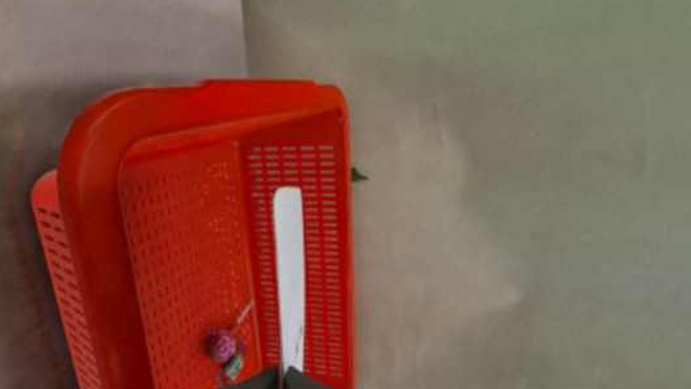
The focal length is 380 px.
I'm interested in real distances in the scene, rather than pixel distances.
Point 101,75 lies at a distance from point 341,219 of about 226 mm.
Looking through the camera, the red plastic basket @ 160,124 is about 139 mm away.
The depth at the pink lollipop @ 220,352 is 311 mm.
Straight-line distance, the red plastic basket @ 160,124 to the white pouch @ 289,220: 68 mm.
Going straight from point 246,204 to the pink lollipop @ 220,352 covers 137 mm.
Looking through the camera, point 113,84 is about 228 mm away.
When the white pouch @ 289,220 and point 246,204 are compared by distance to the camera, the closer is the white pouch @ 289,220.
